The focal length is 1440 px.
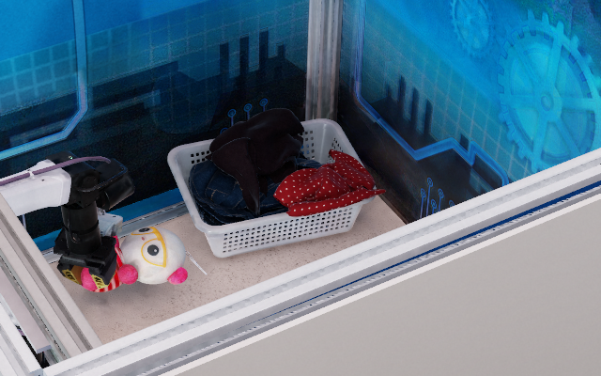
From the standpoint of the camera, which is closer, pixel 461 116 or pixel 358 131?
pixel 461 116

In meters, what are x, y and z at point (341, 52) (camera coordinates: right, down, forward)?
(0.081, -0.270, 2.856)

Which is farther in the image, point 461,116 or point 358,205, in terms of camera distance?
point 358,205

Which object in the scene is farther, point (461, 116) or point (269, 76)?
point (269, 76)

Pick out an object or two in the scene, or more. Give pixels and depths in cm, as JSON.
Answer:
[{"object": "white laundry basket", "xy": [219, 248], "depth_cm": 265.9}, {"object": "plush toy", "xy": [151, 259], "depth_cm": 248.4}, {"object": "dark crumpled garment", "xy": [237, 150], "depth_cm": 268.3}, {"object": "red skirt", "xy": [343, 188], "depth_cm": 262.6}]

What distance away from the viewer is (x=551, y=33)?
7.281 ft

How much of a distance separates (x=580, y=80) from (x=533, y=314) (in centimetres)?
90.7

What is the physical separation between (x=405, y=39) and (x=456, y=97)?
0.562ft

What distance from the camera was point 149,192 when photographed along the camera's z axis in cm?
283.1

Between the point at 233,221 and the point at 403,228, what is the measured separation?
143.0 cm

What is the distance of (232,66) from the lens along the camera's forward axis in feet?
9.040

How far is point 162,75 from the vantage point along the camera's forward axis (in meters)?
2.676

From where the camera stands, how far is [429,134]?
103.97 inches

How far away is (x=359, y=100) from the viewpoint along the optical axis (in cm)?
285.2

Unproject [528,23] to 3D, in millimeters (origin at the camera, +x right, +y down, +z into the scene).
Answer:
(359, -259, 2265)

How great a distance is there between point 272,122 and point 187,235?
0.271 metres

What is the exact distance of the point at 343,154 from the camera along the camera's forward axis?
8.996 feet

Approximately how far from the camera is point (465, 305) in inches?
50.62
